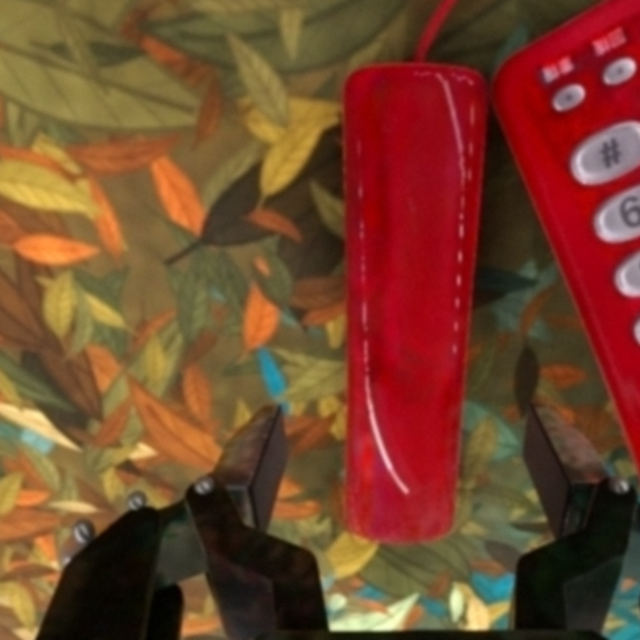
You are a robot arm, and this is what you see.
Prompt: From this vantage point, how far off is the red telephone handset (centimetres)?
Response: 17.9 centimetres

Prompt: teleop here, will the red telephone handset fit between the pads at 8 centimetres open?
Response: yes

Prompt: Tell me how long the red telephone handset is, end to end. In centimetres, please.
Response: 18.4 centimetres

